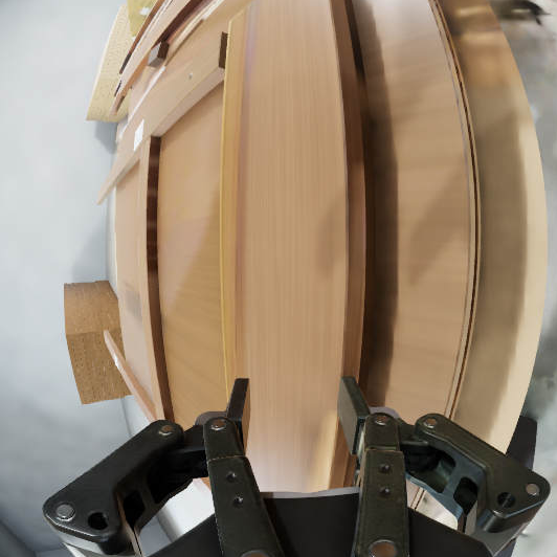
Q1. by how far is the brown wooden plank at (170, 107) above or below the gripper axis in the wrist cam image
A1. Up: 0.25 m

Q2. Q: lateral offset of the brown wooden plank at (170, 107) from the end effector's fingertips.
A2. Left: 0.14 m

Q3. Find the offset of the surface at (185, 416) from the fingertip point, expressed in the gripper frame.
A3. Left: 0.14 m, down: 0.18 m and forward: 0.22 m

